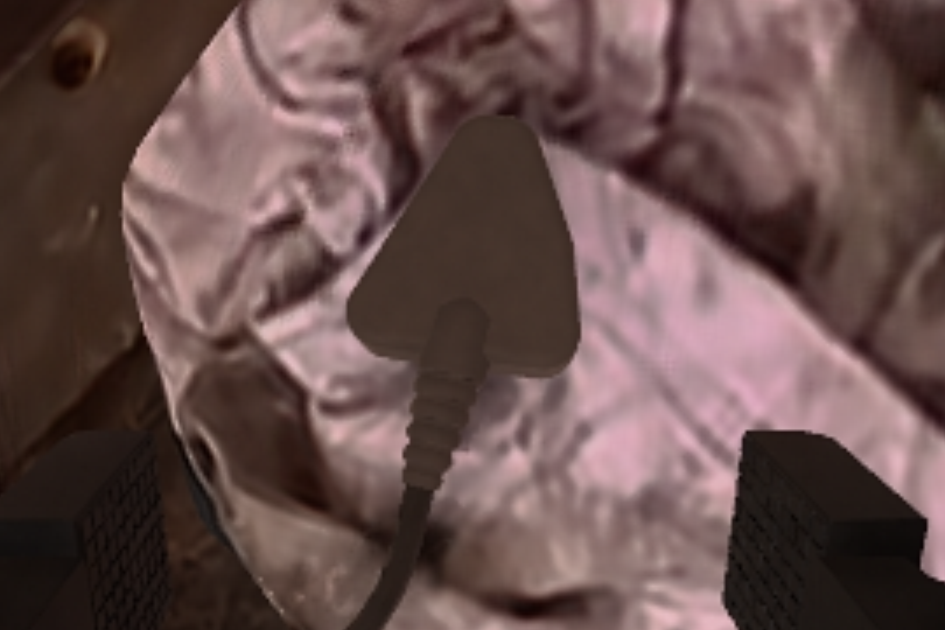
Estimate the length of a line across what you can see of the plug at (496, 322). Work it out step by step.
True size ≈ 3.2 cm
Opposite edges: (381, 248), (564, 367)
Size in pixels = √((564 - 381)² + (367 - 248)²) = 218 px
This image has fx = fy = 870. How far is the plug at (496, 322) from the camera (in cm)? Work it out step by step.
Distance from the camera = focal length · true size / size in pixels = 870 · 3.2 / 218 = 12.8 cm
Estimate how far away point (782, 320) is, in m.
0.133
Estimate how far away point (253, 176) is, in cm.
15.9
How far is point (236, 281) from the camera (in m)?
0.159
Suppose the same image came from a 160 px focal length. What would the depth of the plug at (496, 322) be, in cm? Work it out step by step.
Distance from the camera = focal length · true size / size in pixels = 160 · 3.2 / 218 = 2.3 cm
